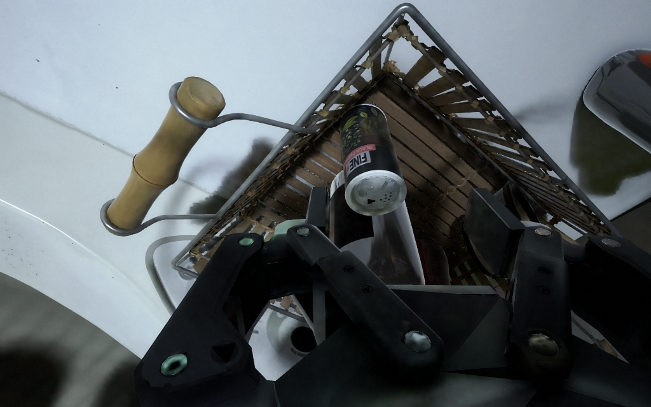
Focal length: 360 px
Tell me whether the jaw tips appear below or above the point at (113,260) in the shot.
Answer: Above.
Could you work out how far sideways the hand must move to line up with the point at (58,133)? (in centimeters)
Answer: Left 26.1 centimeters.
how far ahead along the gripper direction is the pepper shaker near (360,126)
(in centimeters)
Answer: 11.5 centimeters.
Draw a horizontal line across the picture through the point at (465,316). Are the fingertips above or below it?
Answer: Above.
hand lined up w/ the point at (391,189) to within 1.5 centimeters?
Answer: Nope.
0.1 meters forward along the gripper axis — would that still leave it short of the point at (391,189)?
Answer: Nope.
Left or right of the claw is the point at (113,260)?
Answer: Left.
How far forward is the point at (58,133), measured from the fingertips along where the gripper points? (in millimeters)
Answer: 143 millimeters.
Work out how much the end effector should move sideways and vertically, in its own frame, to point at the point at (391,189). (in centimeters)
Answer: Right 1.0 centimeters and down 2.4 centimeters.
